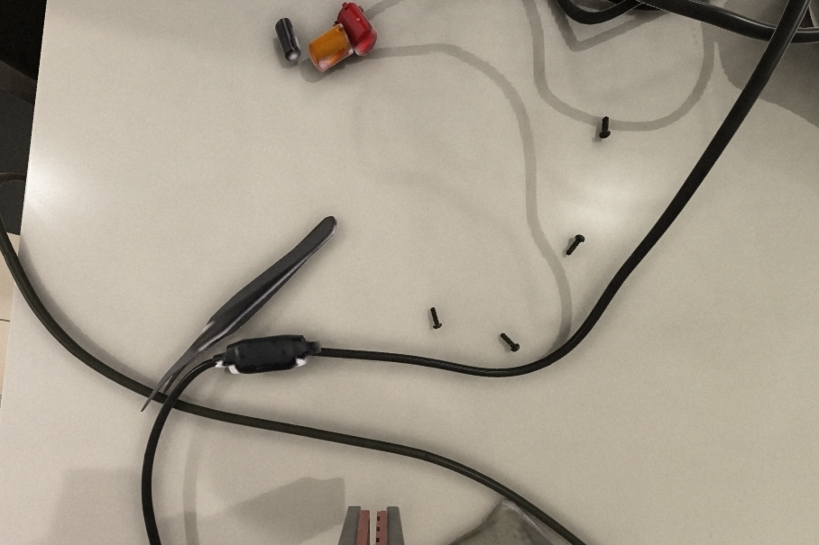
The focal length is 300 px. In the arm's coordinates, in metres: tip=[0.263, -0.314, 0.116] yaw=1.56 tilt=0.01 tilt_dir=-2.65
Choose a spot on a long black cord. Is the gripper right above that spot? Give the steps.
Long black cord: pixel (400, 448)
Spot straight below the gripper: (377, 476)
Gap right in the image ~ 0.011 m
Gap up in the image ~ 0.015 m
Image right, in the arm's axes = (cos(yaw), sin(yaw)) = (cos(1.56), sin(1.56)) = (0.011, 1.000)
Image up, in the arm's axes = (-sin(yaw), cos(yaw)) = (-1.000, 0.011)
Move = gap right * image right + gap up * image up = 0.011 * (0.011, 1.000) + 0.015 * (-1.000, 0.011) = (-0.015, 0.011) m
Target = tip + move = (0.263, -0.314) + (-0.015, 0.011) = (0.248, -0.303) m
Length of the move = sqrt((-0.015)**2 + 0.011**2) = 0.019 m
Lined up (within 0.02 m)? 0.019 < 0.02, so yes
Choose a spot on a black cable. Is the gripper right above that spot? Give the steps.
Black cable: pixel (251, 359)
Spot straight below the gripper: (377, 476)
Gap right in the image ~ -0.050 m
Gap up in the image ~ 0.054 m
Image right, in the arm's axes = (cos(yaw), sin(yaw)) = (cos(1.56), sin(1.56)) = (0.011, 1.000)
Image up, in the arm's axes = (-sin(yaw), cos(yaw)) = (-1.000, 0.011)
Move = gap right * image right + gap up * image up = -0.050 * (0.011, 1.000) + 0.054 * (-1.000, 0.011) = (-0.055, -0.049) m
Target = tip + move = (0.263, -0.314) + (-0.055, -0.049) = (0.208, -0.363) m
Length of the move = sqrt((-0.055)**2 + (-0.049)**2) = 0.074 m
Lined up (within 0.02 m)? 0.074 >= 0.02, so no
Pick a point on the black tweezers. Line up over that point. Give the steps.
Black tweezers: pixel (308, 244)
Spot straight below the gripper: (377, 476)
Gap right in the image ~ -0.028 m
Gap up in the image ~ 0.102 m
Image right, in the arm's axes = (cos(yaw), sin(yaw)) = (cos(1.56), sin(1.56)) = (0.011, 1.000)
Image up, in the arm's axes = (-sin(yaw), cos(yaw)) = (-1.000, 0.011)
Move = gap right * image right + gap up * image up = -0.028 * (0.011, 1.000) + 0.102 * (-1.000, 0.011) = (-0.102, -0.027) m
Target = tip + move = (0.263, -0.314) + (-0.102, -0.027) = (0.161, -0.341) m
Length of the move = sqrt((-0.102)**2 + (-0.027)**2) = 0.106 m
Already lined up (within 0.02 m)? 0.106 >= 0.02, so no
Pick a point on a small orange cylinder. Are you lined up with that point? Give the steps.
Small orange cylinder: pixel (333, 46)
Spot straight below the gripper: (377, 476)
Gap right in the image ~ -0.017 m
Gap up in the image ~ 0.177 m
Image right, in the arm's axes = (cos(yaw), sin(yaw)) = (cos(1.56), sin(1.56)) = (0.011, 1.000)
Image up, in the arm's axes = (-sin(yaw), cos(yaw)) = (-1.000, 0.011)
Move = gap right * image right + gap up * image up = -0.017 * (0.011, 1.000) + 0.177 * (-1.000, 0.011) = (-0.177, -0.015) m
Target = tip + move = (0.263, -0.314) + (-0.177, -0.015) = (0.086, -0.329) m
Length of the move = sqrt((-0.177)**2 + (-0.015)**2) = 0.178 m
Lined up (within 0.02 m)? 0.178 >= 0.02, so no
